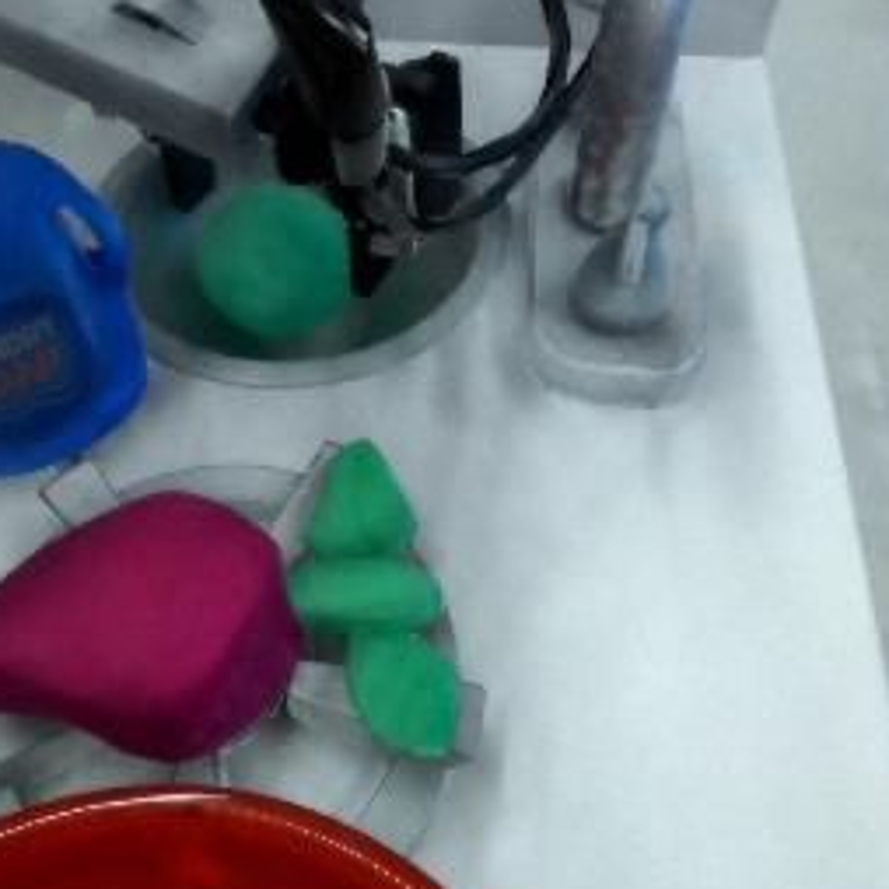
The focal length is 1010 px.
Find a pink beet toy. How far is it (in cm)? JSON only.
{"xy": [197, 652], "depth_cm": 22.0}
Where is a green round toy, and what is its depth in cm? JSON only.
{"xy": [299, 257], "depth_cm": 39.2}
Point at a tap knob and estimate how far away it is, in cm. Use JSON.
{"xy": [607, 292], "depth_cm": 31.4}
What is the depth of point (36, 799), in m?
0.251
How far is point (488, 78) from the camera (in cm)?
44.6
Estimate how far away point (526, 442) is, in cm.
32.0
